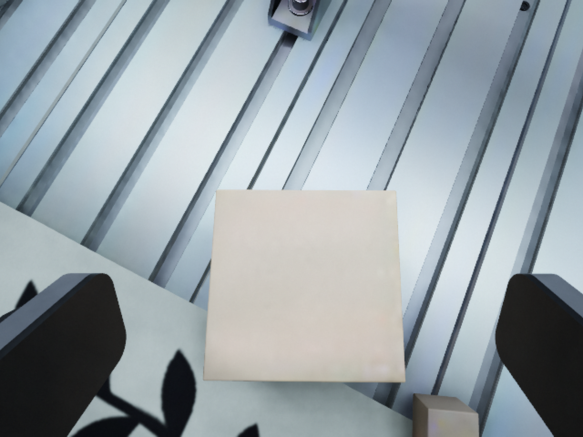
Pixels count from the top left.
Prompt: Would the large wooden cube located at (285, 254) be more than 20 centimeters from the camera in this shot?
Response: No.

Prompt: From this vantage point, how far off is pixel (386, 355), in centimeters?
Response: About 9 centimeters from the camera.

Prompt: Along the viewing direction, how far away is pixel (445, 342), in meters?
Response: It's about 0.15 meters away.

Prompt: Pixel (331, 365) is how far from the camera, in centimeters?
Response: 10 centimeters from the camera.

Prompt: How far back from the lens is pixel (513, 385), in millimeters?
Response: About 143 millimeters.

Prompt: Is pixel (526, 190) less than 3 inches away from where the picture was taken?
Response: No.

